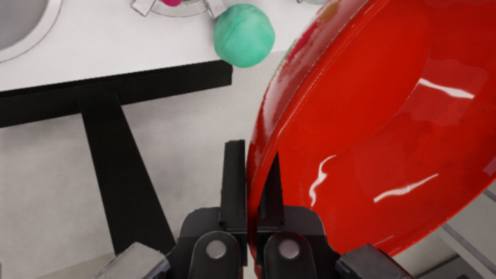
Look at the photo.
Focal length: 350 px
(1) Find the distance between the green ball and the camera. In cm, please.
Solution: 34.3
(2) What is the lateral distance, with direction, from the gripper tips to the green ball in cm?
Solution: left: 0.4
